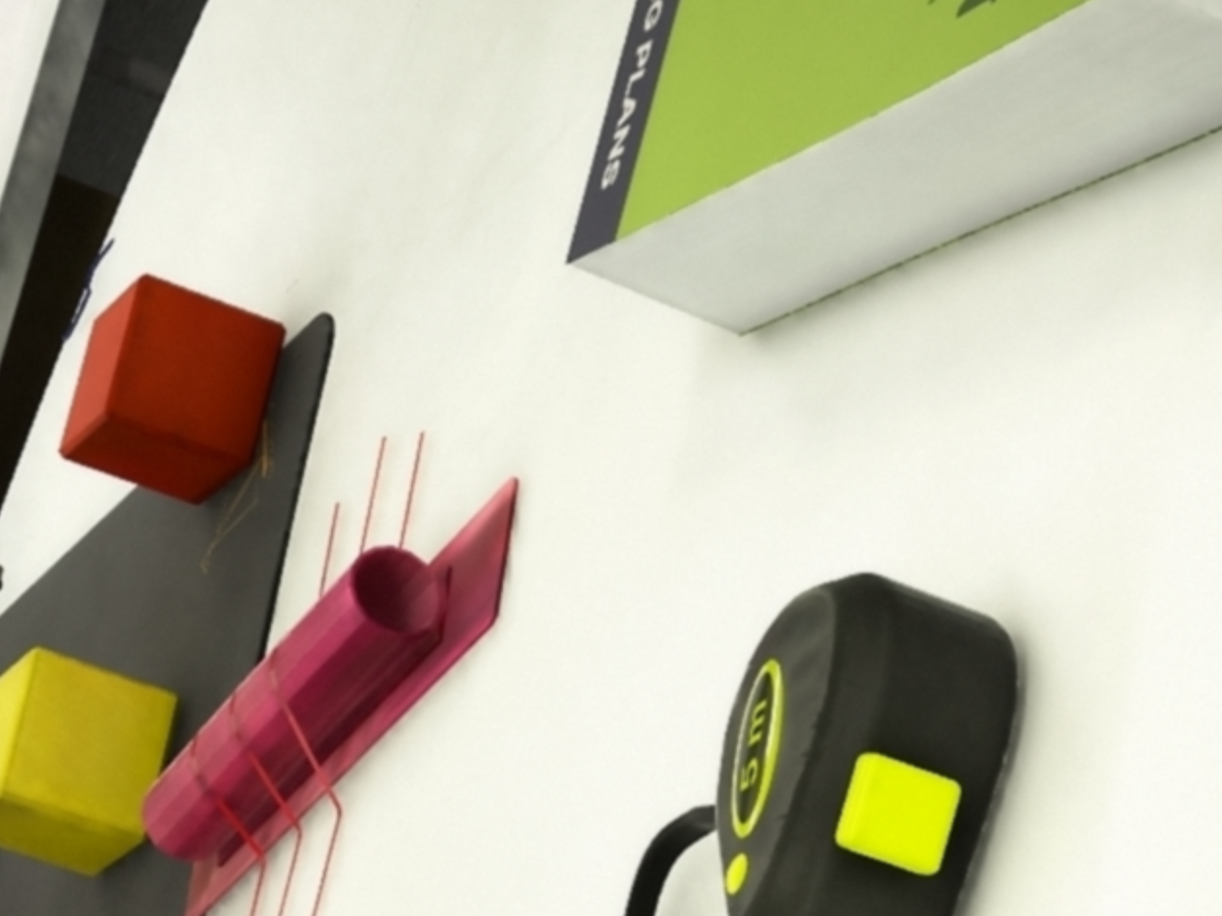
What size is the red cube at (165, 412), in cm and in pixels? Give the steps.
Actual size ≈ 6.6 cm
Edge pixels: (140, 484), (206, 296)
Apparent size = sqrt((206 - 140)^2 + (484 - 296)^2) = 199 px
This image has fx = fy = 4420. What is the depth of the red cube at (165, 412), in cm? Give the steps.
Distance = focal length * actual size / apparent size = 4420 * 6.6 / 199 = 146.6 cm
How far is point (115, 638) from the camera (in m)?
1.47
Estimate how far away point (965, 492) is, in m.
0.88
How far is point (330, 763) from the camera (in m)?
1.21
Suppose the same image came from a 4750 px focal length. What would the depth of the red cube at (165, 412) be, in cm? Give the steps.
Distance = focal length * actual size / apparent size = 4750 * 6.6 / 199 = 157.5 cm
